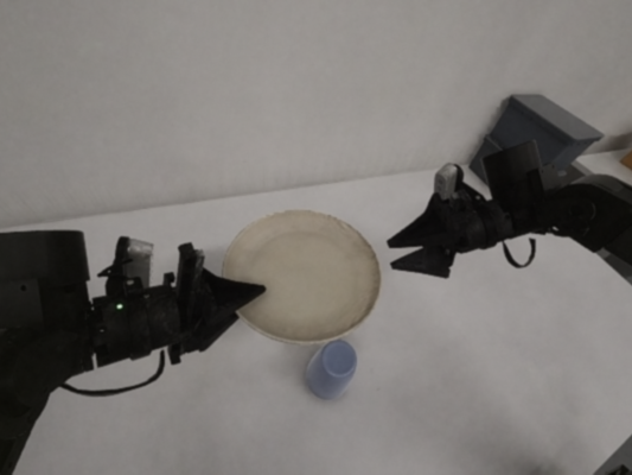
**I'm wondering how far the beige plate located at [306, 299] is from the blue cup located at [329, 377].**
I get 14.5cm.

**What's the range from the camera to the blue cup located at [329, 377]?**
Roughly 40.4cm.

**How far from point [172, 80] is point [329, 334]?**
Straight line: 49.2cm.

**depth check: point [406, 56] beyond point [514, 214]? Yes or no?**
yes

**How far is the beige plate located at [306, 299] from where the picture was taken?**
About 34.0cm.

